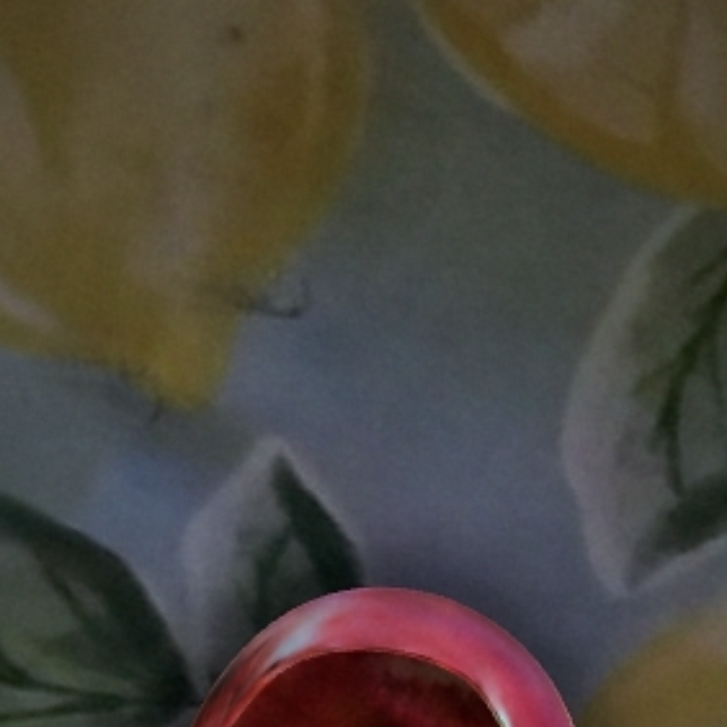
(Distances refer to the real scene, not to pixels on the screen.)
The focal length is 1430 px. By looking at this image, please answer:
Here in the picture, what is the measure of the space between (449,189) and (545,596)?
0.156 ft

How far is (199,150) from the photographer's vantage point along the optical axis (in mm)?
161

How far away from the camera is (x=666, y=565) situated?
162 mm

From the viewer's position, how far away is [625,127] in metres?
0.16

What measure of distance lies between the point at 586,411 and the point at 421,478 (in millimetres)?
20

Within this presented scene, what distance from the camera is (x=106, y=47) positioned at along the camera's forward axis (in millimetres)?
160

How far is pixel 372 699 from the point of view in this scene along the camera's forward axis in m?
0.16

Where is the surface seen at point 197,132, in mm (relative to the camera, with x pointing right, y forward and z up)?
(-19, 161, 26)

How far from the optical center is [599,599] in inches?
6.42

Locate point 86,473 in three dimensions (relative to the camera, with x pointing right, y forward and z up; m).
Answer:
(-0.031, 0.164, -0.012)

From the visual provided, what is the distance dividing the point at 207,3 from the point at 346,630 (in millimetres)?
70

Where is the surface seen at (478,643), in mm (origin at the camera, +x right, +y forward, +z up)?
(12, 144, -28)

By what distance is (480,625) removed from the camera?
15.0cm

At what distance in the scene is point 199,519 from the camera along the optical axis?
16.4cm

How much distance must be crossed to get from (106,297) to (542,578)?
0.06 meters

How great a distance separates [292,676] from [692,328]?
0.194 ft

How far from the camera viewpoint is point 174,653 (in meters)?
0.17

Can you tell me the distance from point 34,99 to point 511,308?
5.8cm
